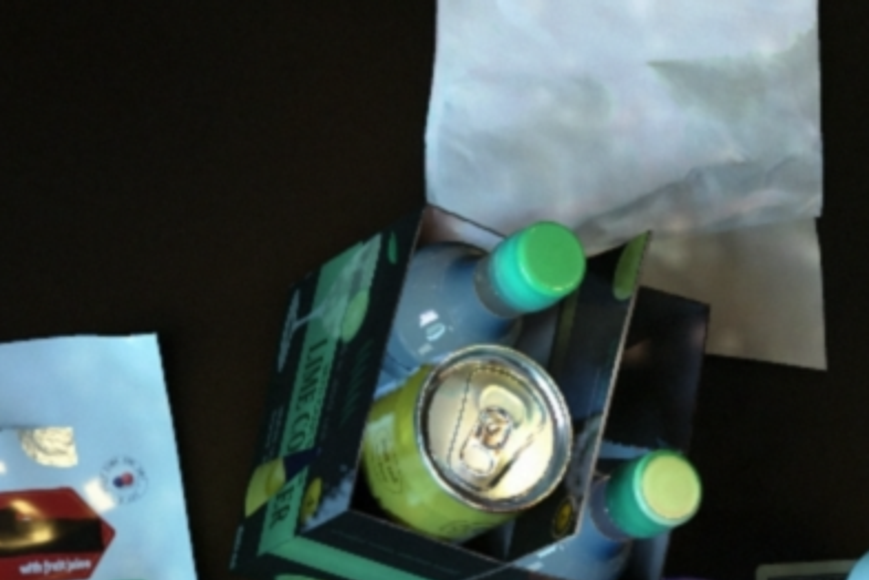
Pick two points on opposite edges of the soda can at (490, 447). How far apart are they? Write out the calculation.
Real span ~ 6.5 cm
Edge pixels: (369, 420), (567, 465)
Span in the image = sqrt((567 - 369)**2 + (465 - 420)**2) = 203 px
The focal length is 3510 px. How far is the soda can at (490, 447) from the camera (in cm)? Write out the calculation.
Distance = focal length * real span / span in the image = 3510 * 6.5 / 203 = 112.4 cm
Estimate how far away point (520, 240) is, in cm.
110.2
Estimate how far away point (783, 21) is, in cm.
137.5
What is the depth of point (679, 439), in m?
1.189
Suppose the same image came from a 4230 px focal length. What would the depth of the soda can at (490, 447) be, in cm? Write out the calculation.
Distance = focal length * real span / span in the image = 4230 * 6.5 / 203 = 135.4 cm
